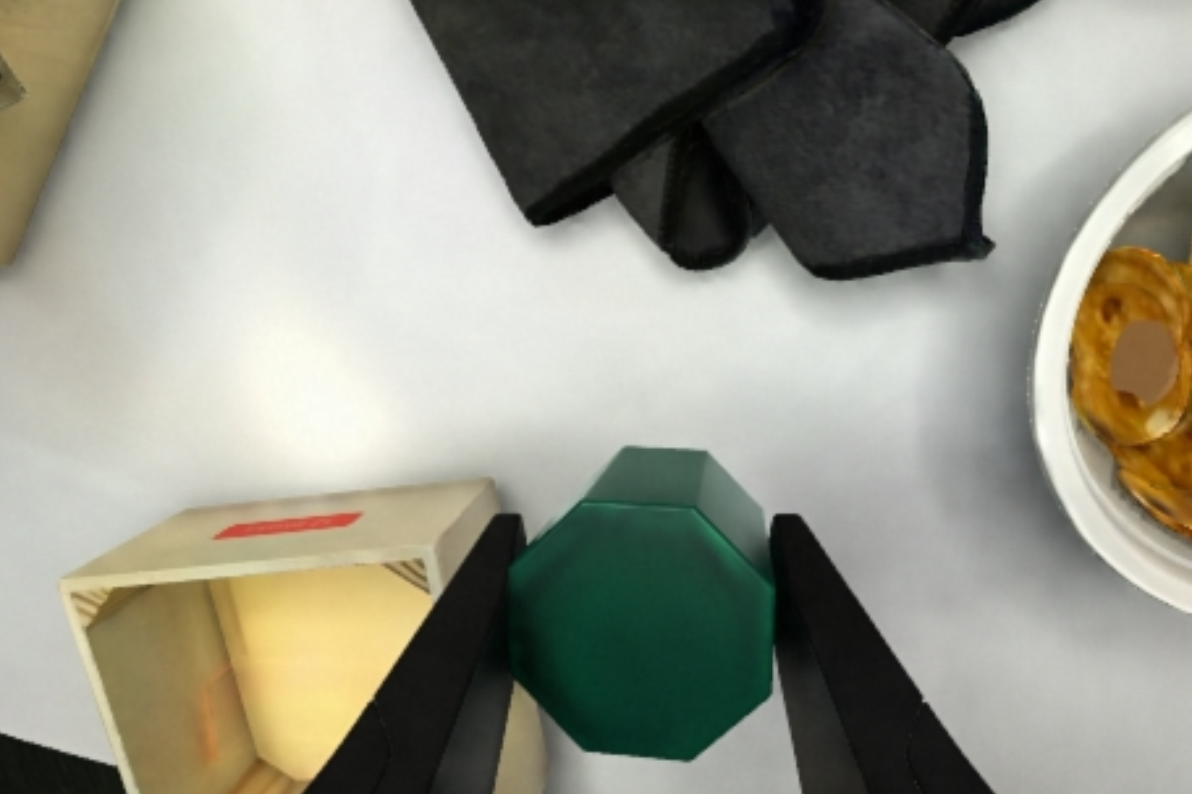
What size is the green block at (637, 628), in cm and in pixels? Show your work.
Actual span ~ 4.8 cm
Endpoints: (550, 716), (760, 506)
Span in the image = sqrt((760 - 550)**2 + (716 - 506)**2) = 297 px
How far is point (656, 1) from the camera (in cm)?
20.8
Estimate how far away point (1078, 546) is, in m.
0.273
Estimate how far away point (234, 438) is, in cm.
29.7
